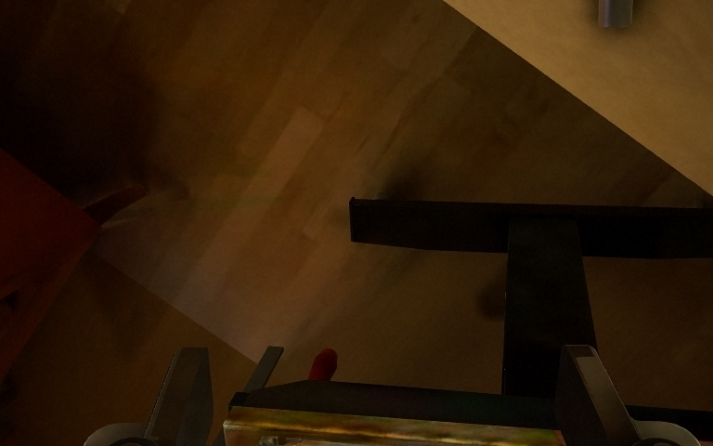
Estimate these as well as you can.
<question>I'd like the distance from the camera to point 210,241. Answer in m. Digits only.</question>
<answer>1.51</answer>
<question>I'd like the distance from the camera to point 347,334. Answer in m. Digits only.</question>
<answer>1.53</answer>
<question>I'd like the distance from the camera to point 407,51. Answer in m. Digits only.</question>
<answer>1.30</answer>
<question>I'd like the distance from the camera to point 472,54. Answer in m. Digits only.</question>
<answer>1.28</answer>
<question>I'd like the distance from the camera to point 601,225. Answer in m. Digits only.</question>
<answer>1.18</answer>
